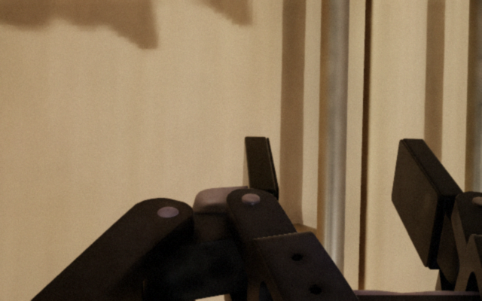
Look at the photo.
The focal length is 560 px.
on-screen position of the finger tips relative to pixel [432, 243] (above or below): above
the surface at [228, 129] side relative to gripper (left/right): left
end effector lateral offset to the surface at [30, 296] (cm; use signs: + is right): -11.0
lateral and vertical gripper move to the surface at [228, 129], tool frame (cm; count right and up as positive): -3.2, -2.0
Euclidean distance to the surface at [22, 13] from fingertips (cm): 13.4
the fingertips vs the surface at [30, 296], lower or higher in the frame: higher
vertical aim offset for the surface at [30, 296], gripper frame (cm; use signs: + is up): -6.9
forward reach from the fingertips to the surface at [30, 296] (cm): 2.4
